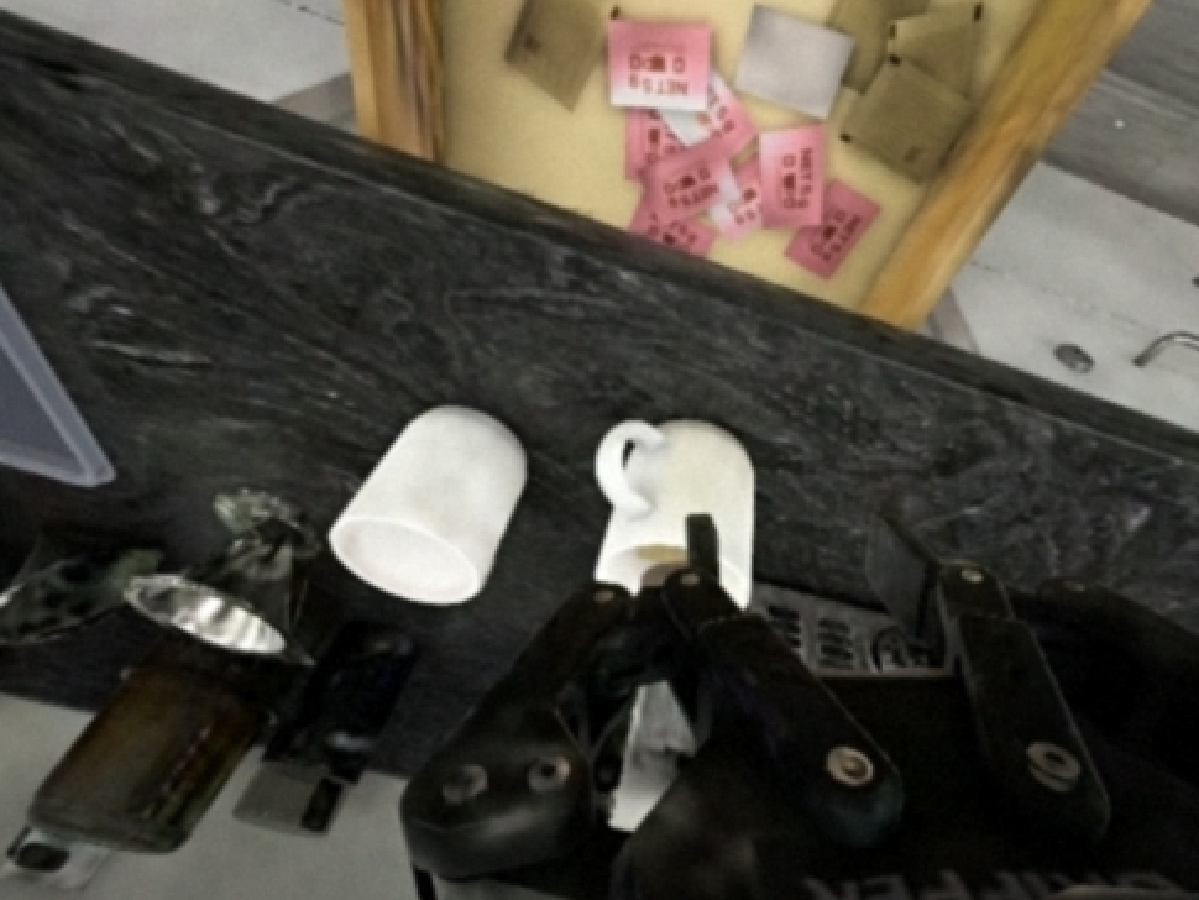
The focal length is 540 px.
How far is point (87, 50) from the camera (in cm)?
23.5
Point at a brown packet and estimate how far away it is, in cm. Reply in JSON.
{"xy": [542, 53], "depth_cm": 31.6}
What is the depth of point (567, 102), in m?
0.335
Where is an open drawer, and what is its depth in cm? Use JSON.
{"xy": [915, 268], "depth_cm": 33.0}
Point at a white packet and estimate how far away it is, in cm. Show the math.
Position in the image: (799, 70)
Edge pixels: (744, 46), (840, 78)
Apparent size = √((840 − 744)² + (78 − 46)²) = 101 px
Real size ≈ 5.7 cm
Depth = focal length × real size ÷ apparent size = 540 × 5.7 ÷ 101 = 30.5 cm
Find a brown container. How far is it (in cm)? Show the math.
Position in the image: (184, 713)
Edge pixels: (106, 701), (224, 787)
Apparent size = √((224 − 106)² + (787 − 701)²) = 146 px
Real size ≈ 10.7 cm
Depth = focal length × real size ÷ apparent size = 540 × 10.7 ÷ 146 = 39.6 cm
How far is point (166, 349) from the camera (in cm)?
31.9
